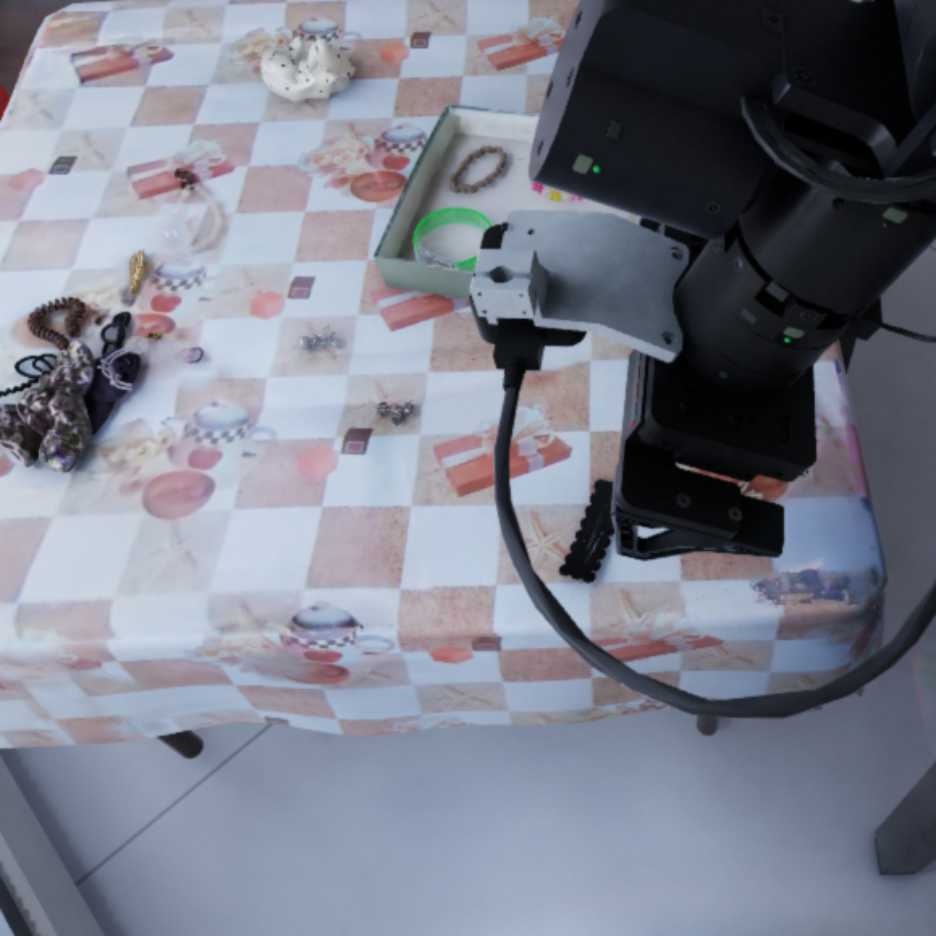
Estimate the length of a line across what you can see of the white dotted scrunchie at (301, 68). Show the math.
Real size ≈ 8.9 cm
Edge pixels: (270, 88), (343, 51)
Size in pixels = √((343 − 270)² + (88 − 51)²) = 82 px
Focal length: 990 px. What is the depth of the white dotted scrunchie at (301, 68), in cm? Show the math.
Distance from the camera = focal length × real size ÷ size in pixels = 990 × 8.9 ÷ 82 = 107.5 cm
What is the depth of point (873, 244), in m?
0.29
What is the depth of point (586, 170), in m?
0.27
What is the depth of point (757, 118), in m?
0.26
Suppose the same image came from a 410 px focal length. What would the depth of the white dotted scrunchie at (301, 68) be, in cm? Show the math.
Distance from the camera = focal length × real size ÷ size in pixels = 410 × 8.9 ÷ 82 = 44.5 cm
